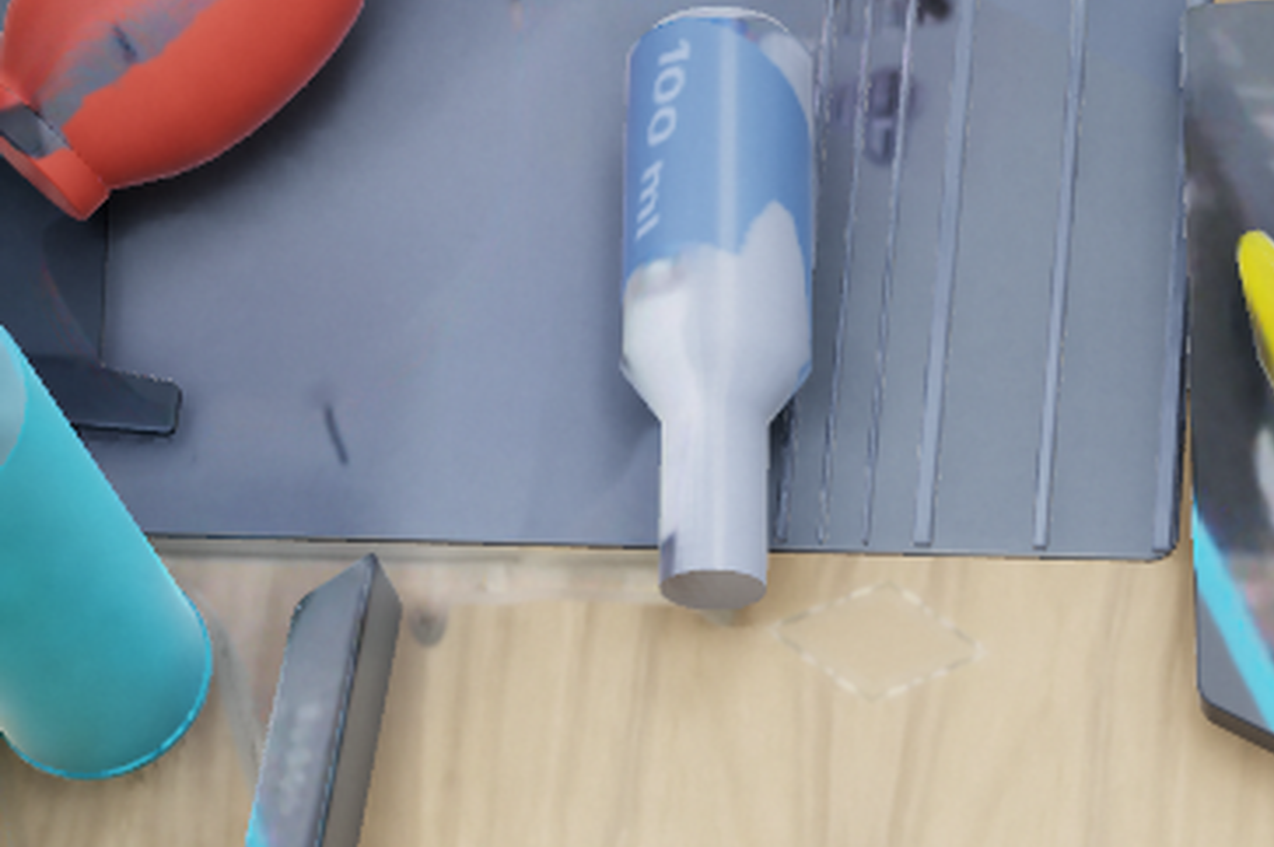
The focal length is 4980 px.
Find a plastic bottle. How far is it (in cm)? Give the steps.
Location: (740, 243)
Edges: (715, 7), (715, 608)
Size in the image = 608 − 7 = 601 px
Physical size ≈ 11.6 cm
Distance from the camera = focal length × physical size / size in the image = 4980 × 11.6 / 601 = 96.1 cm
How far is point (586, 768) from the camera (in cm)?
93.0
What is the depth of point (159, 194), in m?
0.985
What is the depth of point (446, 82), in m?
0.986
